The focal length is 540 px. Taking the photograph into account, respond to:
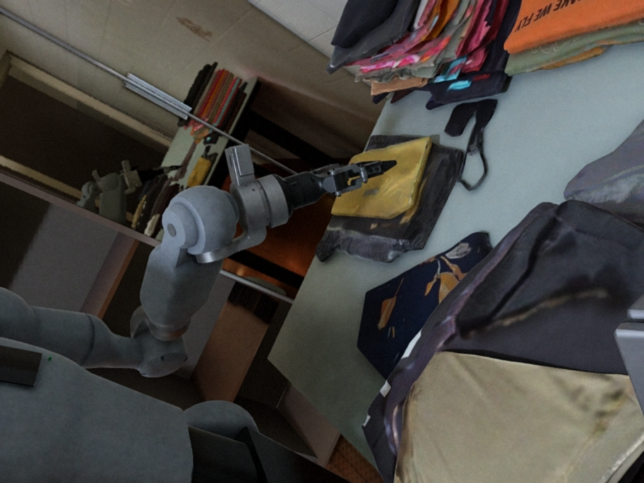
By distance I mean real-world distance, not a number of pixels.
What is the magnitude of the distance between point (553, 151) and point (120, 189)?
1236mm

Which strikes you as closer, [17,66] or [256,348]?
[17,66]

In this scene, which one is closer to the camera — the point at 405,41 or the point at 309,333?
the point at 405,41

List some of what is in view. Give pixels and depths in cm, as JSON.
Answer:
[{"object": "dark gray folded cloth", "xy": [428, 205], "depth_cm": 84.8}]

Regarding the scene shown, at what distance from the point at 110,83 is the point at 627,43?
1307mm

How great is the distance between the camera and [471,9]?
81.2cm

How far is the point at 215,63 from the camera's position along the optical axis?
1.618m

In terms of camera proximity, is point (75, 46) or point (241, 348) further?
point (241, 348)

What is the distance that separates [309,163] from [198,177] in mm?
374

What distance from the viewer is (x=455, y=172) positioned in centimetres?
83.5

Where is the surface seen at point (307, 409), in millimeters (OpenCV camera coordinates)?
(-60, 682, 2173)

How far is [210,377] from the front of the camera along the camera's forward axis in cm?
201.4

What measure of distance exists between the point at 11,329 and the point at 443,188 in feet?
2.148

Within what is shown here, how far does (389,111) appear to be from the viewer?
1.122 m

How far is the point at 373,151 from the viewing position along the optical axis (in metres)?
1.044

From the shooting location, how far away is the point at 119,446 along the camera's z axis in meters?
0.546

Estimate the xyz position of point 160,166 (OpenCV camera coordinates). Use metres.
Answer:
(-0.481, -0.221, 1.590)

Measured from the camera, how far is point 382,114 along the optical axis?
45.02 inches
